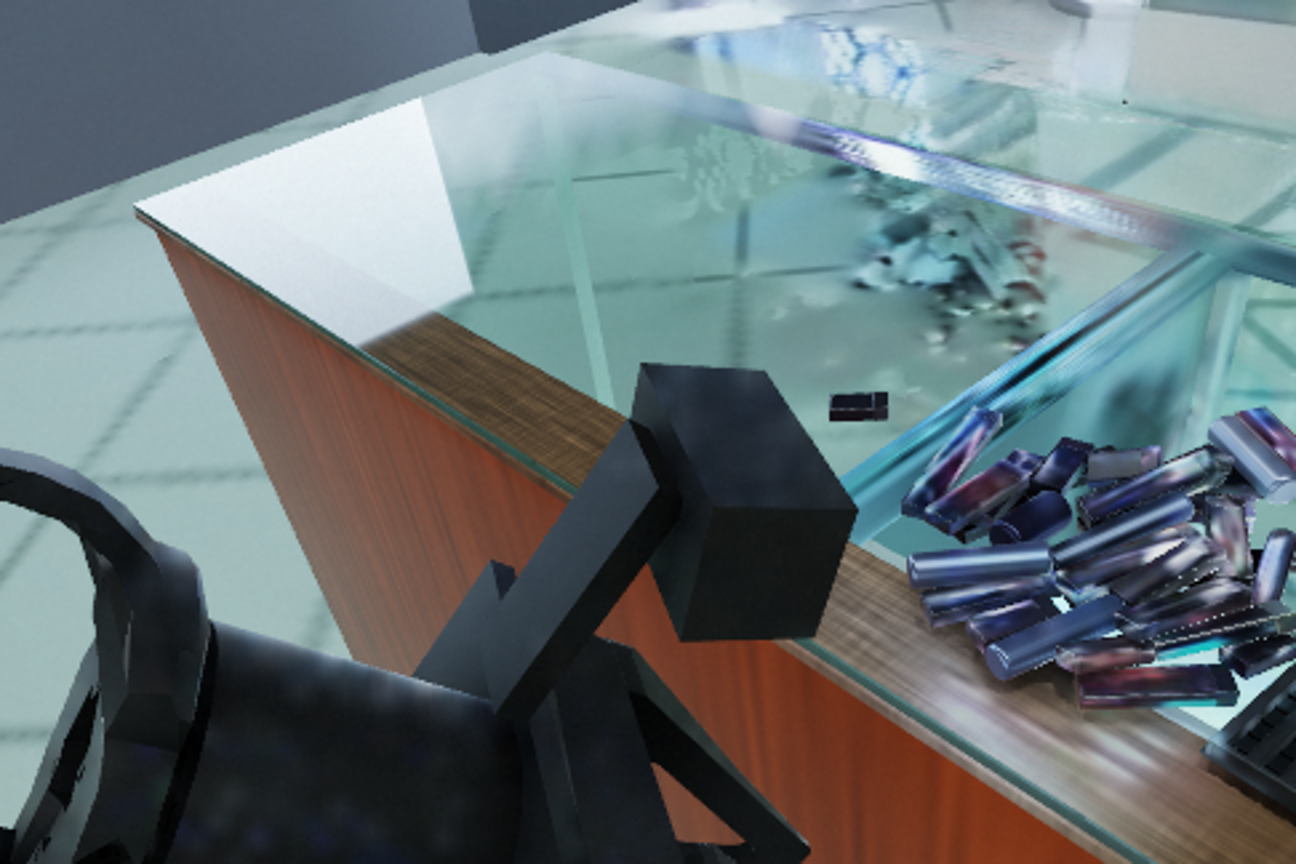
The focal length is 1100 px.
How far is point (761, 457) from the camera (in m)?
0.163
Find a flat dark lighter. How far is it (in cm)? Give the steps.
Pixel: (1164, 580)
Edges: (1122, 599), (1218, 544)
Size in pixels = √((1218 - 1122)² + (599 - 544)²) = 111 px
Actual size ≈ 6.2 cm
Depth = focal length × actual size / size in pixels = 1100 × 6.2 / 111 = 61.4 cm
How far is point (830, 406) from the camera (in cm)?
79.2
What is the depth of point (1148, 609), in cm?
59.2
